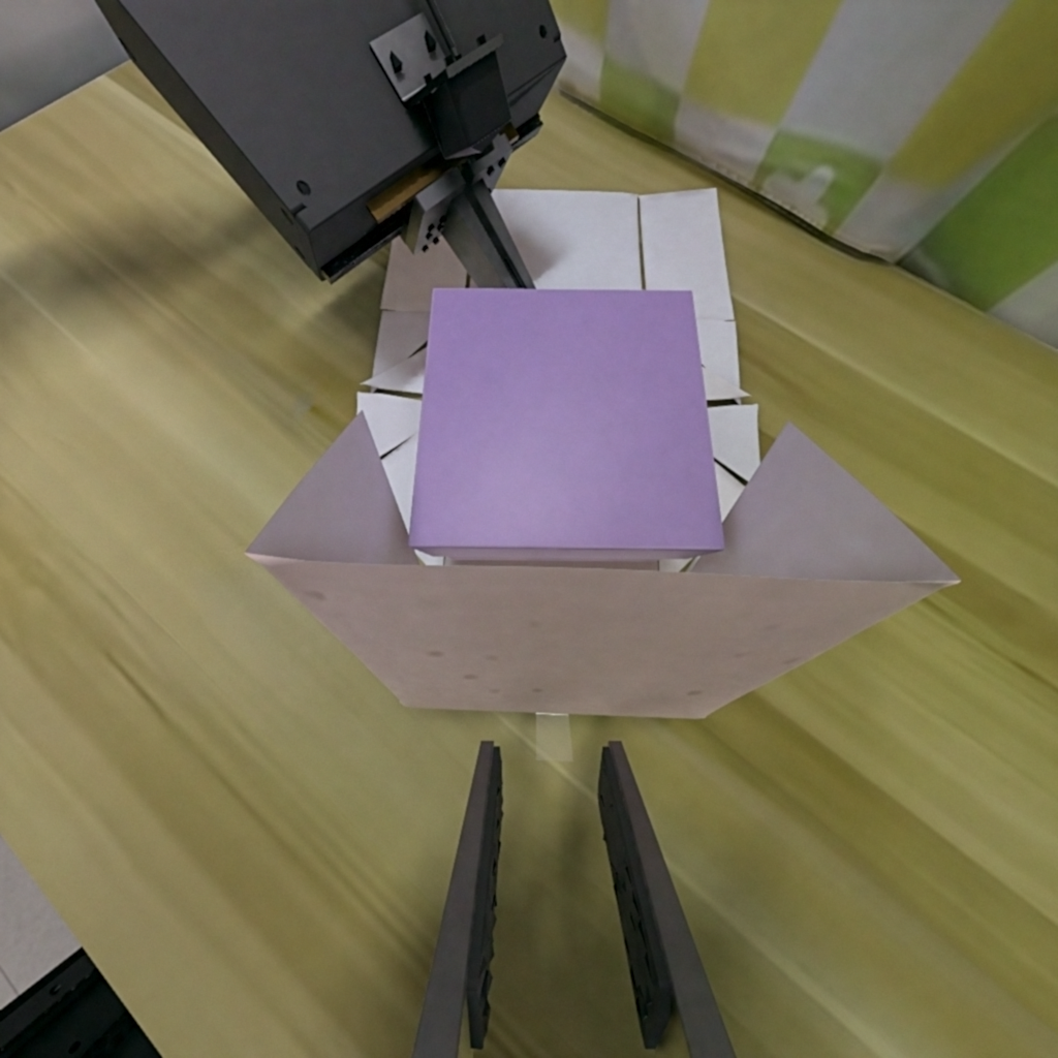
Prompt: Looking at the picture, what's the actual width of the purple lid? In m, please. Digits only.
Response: 0.118

